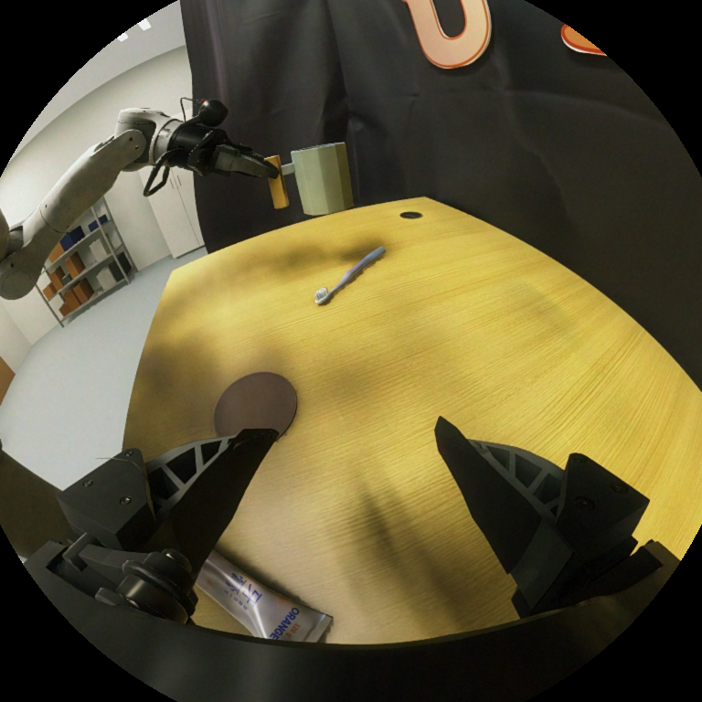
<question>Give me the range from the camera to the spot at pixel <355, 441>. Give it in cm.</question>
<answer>23</answer>
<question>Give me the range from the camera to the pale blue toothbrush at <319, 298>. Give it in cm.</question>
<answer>38</answer>
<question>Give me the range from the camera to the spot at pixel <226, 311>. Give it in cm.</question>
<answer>41</answer>
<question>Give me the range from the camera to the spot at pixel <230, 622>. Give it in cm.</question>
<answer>12</answer>
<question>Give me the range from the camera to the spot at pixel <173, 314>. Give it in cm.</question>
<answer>44</answer>
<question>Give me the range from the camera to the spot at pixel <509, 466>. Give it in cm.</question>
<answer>7</answer>
